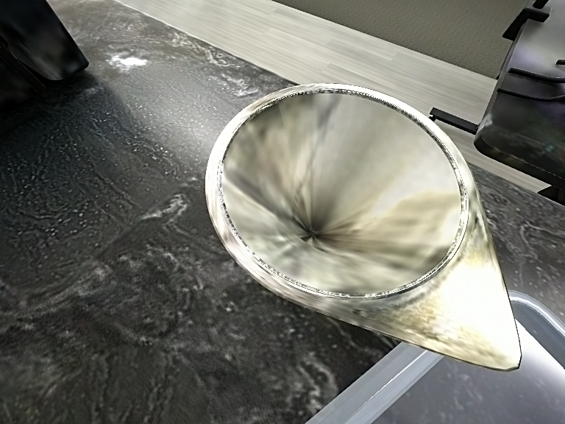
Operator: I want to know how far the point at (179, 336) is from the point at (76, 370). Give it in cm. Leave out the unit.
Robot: 6.1
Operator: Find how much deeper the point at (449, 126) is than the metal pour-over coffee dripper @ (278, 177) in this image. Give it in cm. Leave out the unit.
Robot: 126.5
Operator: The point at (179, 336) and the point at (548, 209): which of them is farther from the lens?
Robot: point at (548, 209)
